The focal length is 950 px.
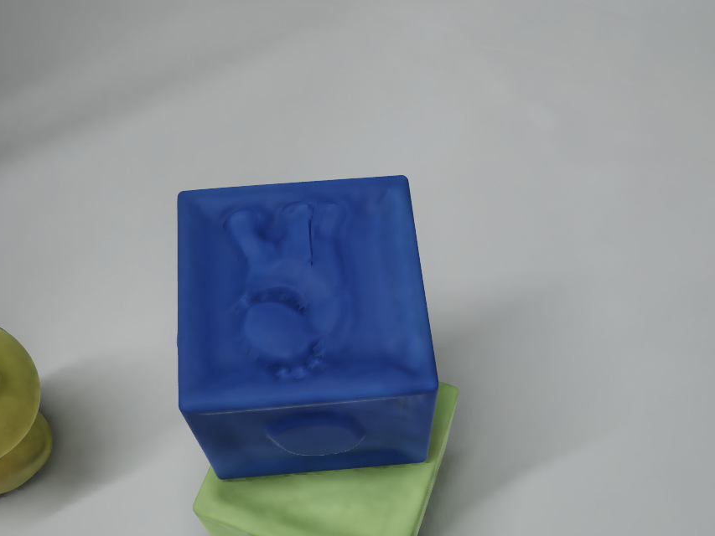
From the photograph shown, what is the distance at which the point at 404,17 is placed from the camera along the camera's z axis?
381 mm

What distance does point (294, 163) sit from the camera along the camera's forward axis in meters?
0.349

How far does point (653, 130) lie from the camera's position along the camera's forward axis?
1.161 ft

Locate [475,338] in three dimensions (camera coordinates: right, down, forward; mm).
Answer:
(39, 23, 315)

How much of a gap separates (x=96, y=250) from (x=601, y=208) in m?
0.179

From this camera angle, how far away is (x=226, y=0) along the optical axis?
386 millimetres

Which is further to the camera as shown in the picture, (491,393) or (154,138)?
(154,138)

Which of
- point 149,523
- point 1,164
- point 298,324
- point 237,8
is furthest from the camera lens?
point 237,8

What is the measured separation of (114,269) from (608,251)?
0.563 feet

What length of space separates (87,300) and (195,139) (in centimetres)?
7.4

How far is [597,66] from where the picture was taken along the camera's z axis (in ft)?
1.208

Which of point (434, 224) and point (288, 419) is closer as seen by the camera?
point (288, 419)

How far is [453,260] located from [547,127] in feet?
0.221

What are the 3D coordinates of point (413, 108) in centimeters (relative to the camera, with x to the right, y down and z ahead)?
(2.1, -6.0, 36.0)

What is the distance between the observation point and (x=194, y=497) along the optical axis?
291 mm

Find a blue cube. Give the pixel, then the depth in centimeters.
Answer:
(308, 332), 19.9 centimeters

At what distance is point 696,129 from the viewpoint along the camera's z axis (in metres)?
0.354

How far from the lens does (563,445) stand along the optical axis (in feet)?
0.977
